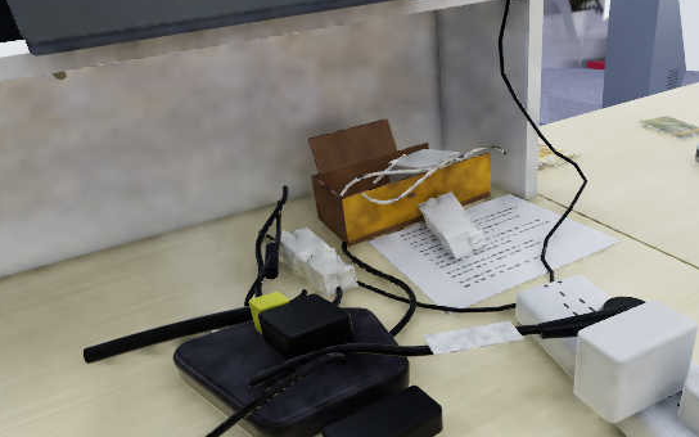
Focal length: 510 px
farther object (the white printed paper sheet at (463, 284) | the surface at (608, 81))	The surface at (608, 81)
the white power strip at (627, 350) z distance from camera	25 centimeters
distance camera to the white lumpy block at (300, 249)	49 centimeters
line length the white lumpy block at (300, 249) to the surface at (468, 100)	30 centimeters
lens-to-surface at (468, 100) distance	64 centimeters
